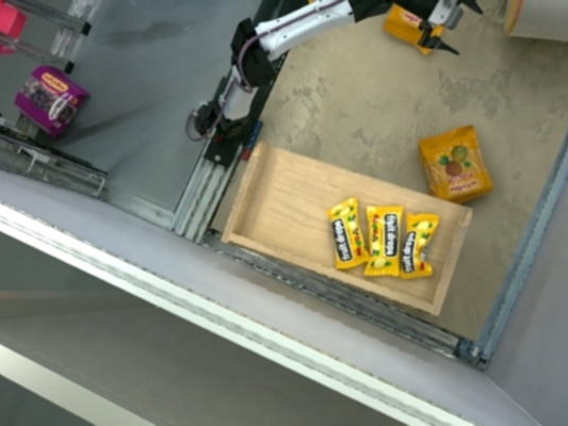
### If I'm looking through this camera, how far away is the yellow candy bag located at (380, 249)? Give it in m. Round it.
1.2 meters

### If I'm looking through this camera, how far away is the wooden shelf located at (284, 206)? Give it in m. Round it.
1.3 meters

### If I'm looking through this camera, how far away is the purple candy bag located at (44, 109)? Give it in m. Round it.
1.8 meters

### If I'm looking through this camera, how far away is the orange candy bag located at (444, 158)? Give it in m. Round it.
1.6 meters

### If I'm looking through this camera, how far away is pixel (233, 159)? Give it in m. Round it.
1.8 meters

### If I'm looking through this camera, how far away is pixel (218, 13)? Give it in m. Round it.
1.8 meters

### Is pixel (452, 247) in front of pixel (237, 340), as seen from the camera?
no

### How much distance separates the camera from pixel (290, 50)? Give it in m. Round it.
1.8 meters

